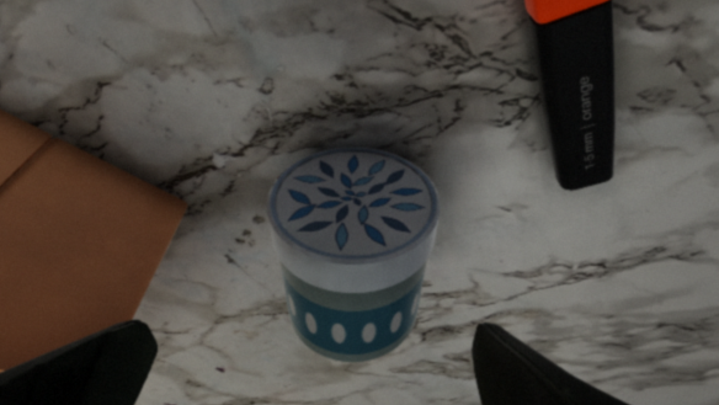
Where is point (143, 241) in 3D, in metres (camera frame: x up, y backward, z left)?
(-0.016, -0.180, 0.089)

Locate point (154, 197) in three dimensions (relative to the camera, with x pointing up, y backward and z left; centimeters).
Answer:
(0.2, -19.6, 9.3)

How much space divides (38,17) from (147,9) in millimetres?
39

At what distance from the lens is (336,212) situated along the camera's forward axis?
0.503 ft

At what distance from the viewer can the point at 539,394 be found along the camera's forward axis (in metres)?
0.08

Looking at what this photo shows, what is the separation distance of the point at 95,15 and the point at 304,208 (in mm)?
99

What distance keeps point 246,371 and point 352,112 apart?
0.737 feet

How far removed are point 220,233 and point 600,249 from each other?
0.20m

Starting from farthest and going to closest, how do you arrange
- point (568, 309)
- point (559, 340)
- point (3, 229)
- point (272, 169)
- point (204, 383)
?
point (204, 383) → point (559, 340) → point (568, 309) → point (272, 169) → point (3, 229)

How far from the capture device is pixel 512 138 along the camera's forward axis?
0.18 meters

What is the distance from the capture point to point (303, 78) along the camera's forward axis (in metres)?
0.16

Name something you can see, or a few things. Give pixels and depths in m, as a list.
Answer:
- black highlighter (585, 58): 0.139 m

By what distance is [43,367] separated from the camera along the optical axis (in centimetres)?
8.4

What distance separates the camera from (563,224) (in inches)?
8.28

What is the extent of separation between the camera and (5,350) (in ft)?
0.43

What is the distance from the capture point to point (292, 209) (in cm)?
15.4

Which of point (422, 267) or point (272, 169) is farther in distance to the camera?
point (272, 169)
